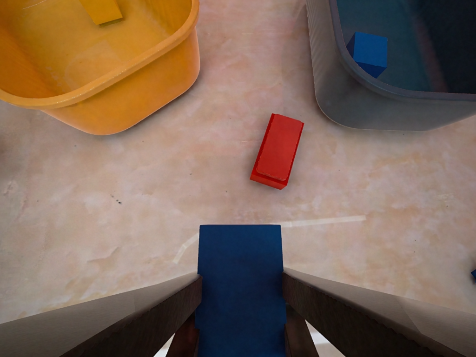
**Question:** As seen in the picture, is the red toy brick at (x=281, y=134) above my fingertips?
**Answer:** Yes.

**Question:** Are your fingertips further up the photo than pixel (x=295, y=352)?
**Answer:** Yes.

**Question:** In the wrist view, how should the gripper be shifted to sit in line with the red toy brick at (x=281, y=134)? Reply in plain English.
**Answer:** Depth aside, aligning with the red toy brick at (x=281, y=134) needs a move of 3.8 centimetres right and 8.6 centimetres up.

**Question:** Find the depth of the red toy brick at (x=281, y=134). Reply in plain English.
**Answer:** The distance between the lens and the red toy brick at (x=281, y=134) is 15.3 centimetres.

